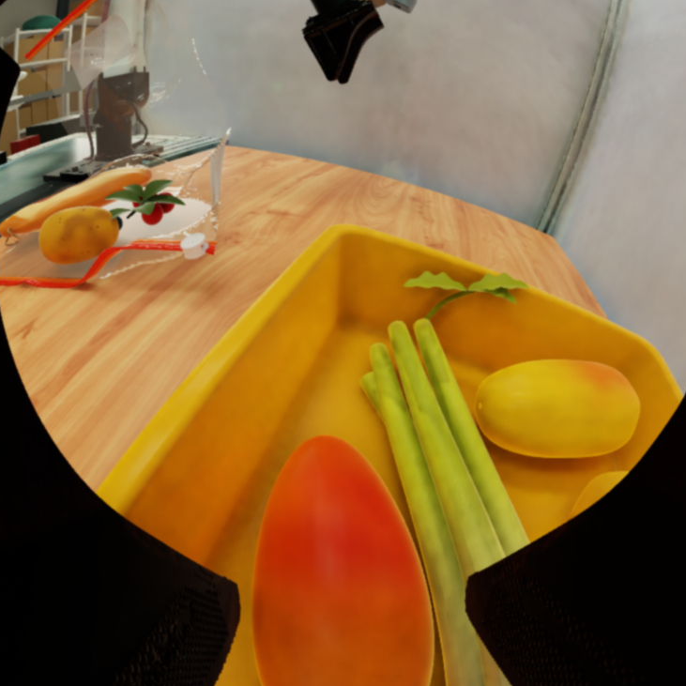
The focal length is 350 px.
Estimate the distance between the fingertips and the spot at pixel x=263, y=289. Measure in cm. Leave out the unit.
21.1
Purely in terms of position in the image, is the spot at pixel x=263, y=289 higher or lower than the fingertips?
higher
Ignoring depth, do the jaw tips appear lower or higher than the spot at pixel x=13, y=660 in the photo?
higher
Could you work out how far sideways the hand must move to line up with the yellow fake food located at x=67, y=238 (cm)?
left: 21.2
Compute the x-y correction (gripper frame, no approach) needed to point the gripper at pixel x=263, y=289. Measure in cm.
left: 5.9 and up: 11.4
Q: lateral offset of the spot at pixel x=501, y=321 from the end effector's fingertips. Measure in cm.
right: 10.0
